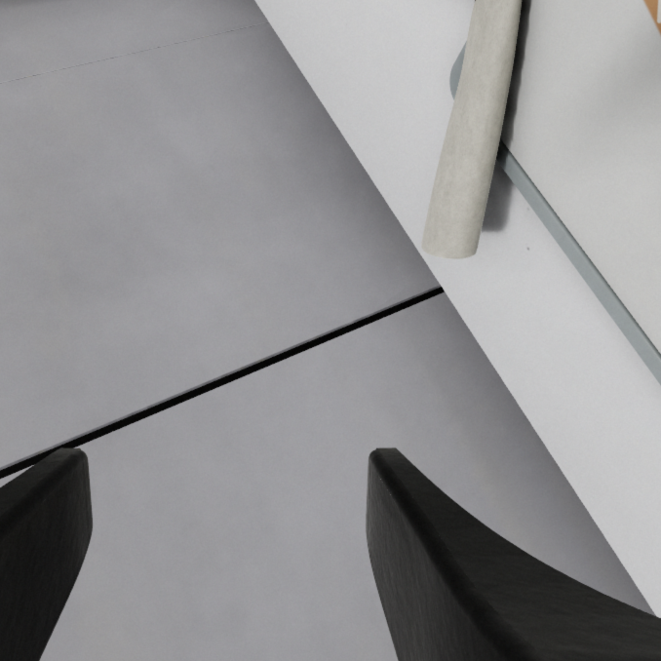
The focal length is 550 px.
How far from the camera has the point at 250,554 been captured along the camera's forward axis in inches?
12.45

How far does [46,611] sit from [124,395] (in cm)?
24.6

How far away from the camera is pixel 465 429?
37.0cm

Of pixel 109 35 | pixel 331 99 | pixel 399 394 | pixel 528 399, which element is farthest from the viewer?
pixel 109 35

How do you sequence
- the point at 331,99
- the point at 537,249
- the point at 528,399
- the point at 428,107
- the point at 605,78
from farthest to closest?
the point at 331,99 → the point at 528,399 → the point at 428,107 → the point at 537,249 → the point at 605,78

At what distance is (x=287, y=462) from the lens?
33.8 centimetres

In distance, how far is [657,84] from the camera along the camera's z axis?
7.56 inches

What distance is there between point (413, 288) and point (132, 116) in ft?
0.854

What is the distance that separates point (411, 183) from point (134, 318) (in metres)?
0.204

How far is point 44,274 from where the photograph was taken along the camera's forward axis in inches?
13.69

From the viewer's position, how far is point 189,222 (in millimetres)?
384

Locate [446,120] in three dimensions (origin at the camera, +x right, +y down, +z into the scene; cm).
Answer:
(6.4, -11.9, 30.5)

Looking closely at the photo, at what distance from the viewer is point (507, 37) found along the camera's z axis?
220 millimetres

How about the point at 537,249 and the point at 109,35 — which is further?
the point at 109,35

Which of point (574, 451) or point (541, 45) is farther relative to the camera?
point (574, 451)

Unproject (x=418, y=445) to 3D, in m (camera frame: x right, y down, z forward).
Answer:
(0.053, 0.070, 0.360)

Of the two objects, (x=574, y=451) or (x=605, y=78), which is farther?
(x=574, y=451)

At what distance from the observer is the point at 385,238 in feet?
1.356

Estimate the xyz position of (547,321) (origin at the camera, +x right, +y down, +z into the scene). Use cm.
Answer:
(11.3, -0.7, 30.3)

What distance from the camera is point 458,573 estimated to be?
76 millimetres

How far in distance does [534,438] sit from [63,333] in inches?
12.22

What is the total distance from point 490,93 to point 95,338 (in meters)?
0.268

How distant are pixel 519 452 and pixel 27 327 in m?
0.324
